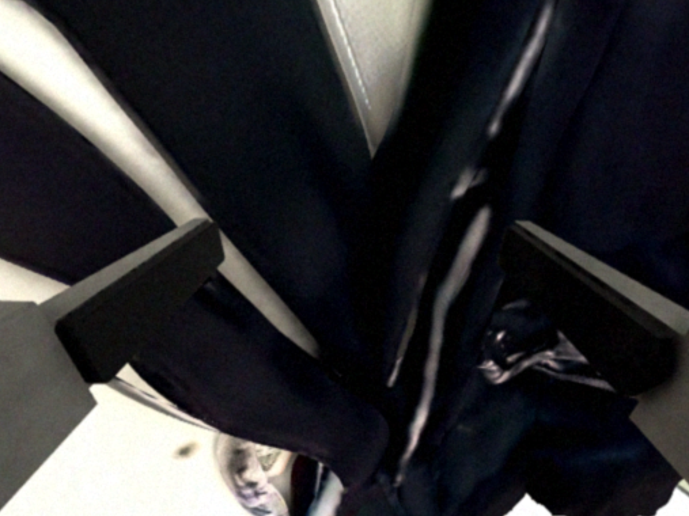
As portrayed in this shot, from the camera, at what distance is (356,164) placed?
0.146m

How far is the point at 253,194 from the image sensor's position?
13.4cm

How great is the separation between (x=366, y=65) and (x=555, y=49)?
0.083 meters

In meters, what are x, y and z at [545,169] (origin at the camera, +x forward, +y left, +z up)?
(0.148, -0.111, 0.049)

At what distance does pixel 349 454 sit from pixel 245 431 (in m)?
0.085

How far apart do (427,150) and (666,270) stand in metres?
0.313

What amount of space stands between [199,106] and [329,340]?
0.463 feet

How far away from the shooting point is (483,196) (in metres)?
0.165

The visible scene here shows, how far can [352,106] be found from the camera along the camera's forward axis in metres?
0.134

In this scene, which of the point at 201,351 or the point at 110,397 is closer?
the point at 201,351

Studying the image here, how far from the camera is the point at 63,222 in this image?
0.351 ft

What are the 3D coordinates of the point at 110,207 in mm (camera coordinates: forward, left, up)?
(109, 89, 20)

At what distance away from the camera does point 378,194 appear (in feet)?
0.516

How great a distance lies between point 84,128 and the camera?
0.106 metres

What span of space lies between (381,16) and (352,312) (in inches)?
6.31

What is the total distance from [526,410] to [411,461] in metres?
0.303

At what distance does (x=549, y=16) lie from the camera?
4.32 inches

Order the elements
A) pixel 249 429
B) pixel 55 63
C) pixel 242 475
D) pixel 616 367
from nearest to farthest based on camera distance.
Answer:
1. pixel 616 367
2. pixel 55 63
3. pixel 249 429
4. pixel 242 475

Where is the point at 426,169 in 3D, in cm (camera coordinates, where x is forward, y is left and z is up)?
(13.3, -4.0, 4.3)

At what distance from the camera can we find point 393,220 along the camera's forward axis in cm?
16.1

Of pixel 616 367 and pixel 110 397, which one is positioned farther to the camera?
pixel 110 397

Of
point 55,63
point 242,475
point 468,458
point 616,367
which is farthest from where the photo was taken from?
point 468,458

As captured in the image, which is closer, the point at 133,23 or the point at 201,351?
the point at 133,23
